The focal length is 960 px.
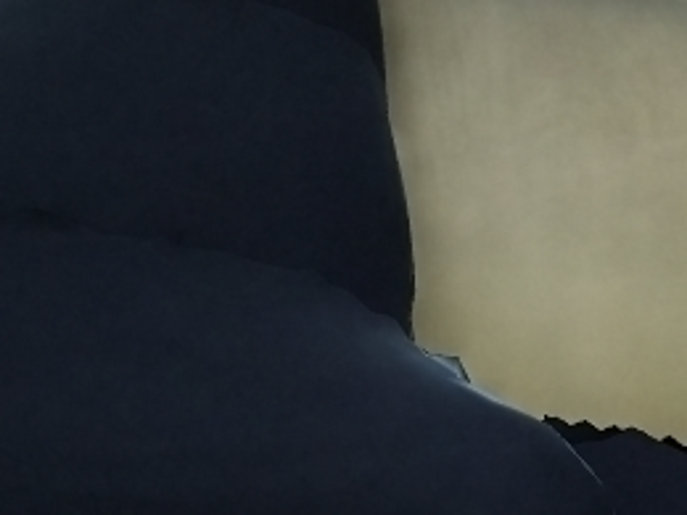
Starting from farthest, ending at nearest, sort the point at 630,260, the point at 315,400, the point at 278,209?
the point at 630,260, the point at 278,209, the point at 315,400

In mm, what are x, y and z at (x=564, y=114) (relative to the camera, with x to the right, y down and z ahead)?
(57, -37, 241)

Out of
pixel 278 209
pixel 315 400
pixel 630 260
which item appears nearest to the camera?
pixel 315 400

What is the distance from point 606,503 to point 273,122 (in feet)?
0.348

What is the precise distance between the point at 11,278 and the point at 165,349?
31mm

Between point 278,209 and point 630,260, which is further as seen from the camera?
point 630,260

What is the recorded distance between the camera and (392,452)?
0.392ft

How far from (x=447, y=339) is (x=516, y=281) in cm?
2.2

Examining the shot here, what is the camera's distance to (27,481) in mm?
124

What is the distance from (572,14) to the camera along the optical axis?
25.7 centimetres

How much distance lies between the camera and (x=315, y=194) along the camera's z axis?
18.0 cm

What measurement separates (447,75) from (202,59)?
77mm

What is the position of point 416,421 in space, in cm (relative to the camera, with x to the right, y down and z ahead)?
(1.0, 2.1, 12.4)

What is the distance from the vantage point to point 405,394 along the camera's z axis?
0.131 m

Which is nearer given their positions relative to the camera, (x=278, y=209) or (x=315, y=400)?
(x=315, y=400)

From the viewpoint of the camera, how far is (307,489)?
0.390ft

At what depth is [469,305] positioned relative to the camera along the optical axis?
0.218 m

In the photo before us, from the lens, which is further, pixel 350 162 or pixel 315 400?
pixel 350 162

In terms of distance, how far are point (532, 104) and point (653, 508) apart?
0.396ft

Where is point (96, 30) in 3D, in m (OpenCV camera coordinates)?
(-0.051, -0.048, 0.203)

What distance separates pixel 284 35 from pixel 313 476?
119 mm

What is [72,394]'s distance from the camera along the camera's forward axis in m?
0.133

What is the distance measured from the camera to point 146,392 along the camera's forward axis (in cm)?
13.2
